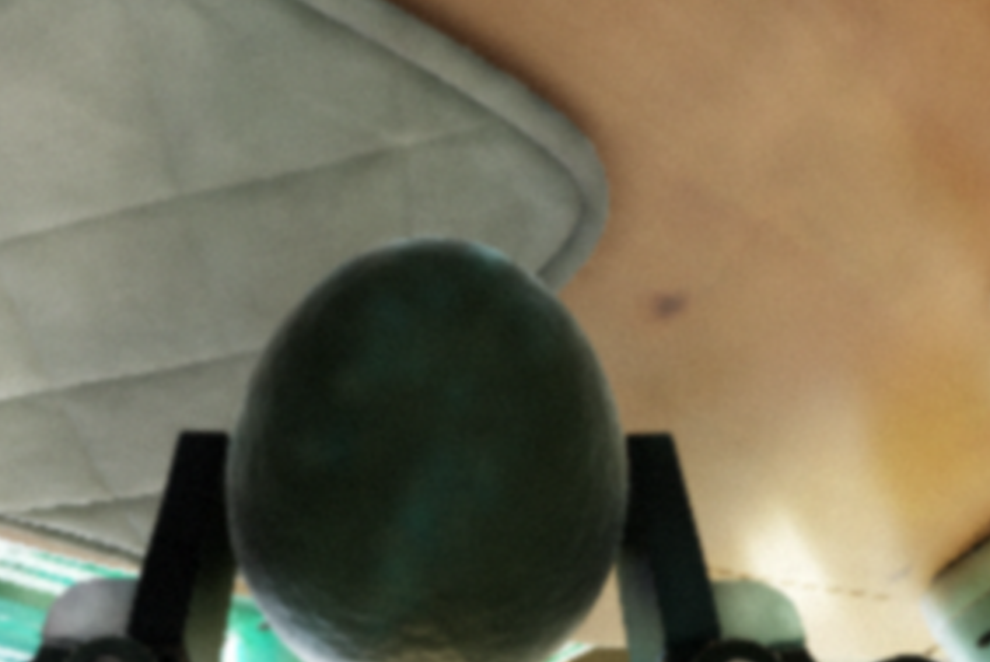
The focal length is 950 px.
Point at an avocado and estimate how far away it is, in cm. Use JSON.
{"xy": [355, 520], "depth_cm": 10.4}
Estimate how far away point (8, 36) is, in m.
0.172
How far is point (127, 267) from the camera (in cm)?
21.7
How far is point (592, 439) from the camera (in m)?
0.112
